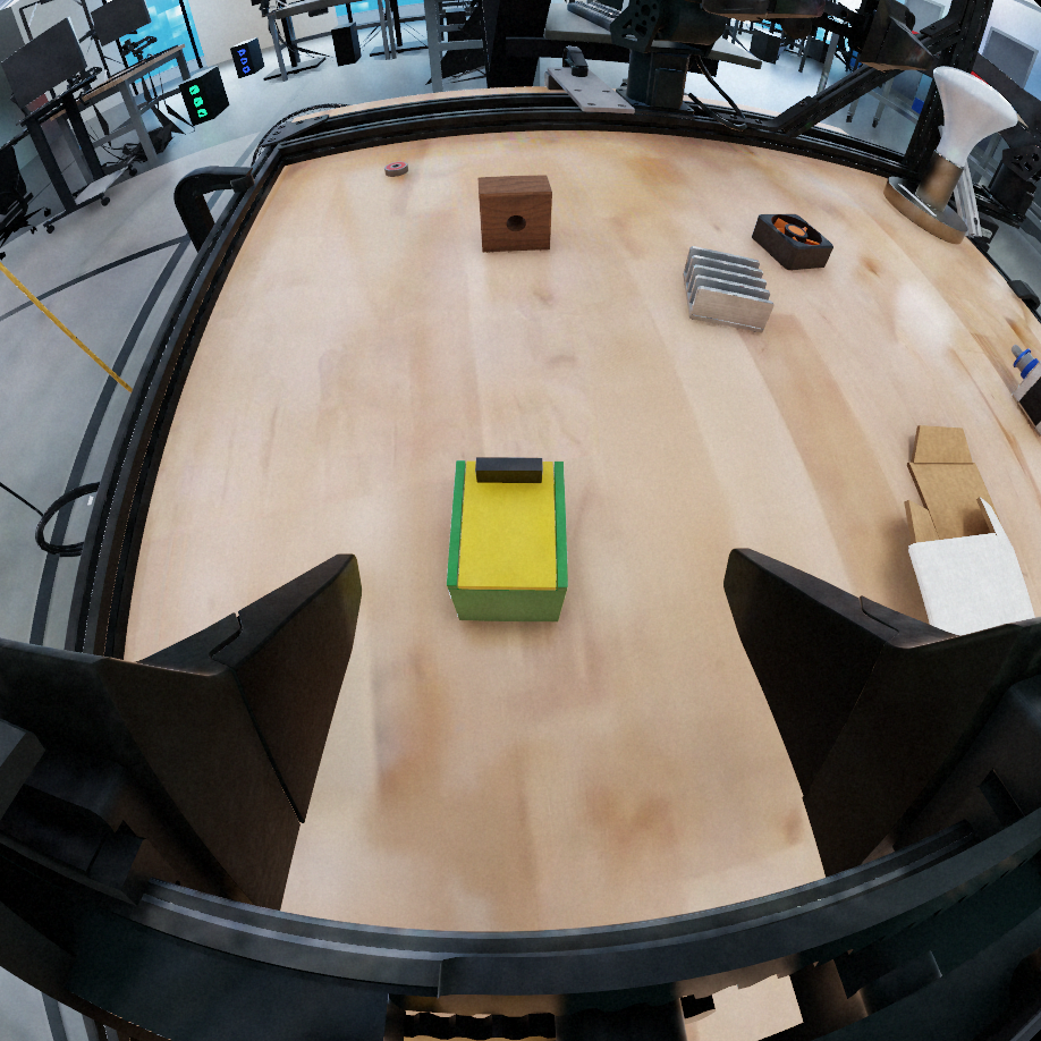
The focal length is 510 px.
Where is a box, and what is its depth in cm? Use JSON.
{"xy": [519, 522], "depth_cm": 15.0}
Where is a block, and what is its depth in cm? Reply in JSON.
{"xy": [504, 219], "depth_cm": 25.2}
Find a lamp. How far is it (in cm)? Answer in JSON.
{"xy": [928, 200], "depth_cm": 32.2}
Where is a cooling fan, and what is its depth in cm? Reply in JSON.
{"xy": [807, 247], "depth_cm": 25.4}
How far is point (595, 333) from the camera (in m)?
0.24
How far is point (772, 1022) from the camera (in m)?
0.10
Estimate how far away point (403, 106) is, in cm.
38.8
